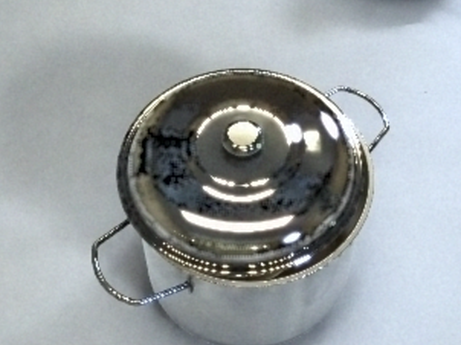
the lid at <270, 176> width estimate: 95 mm
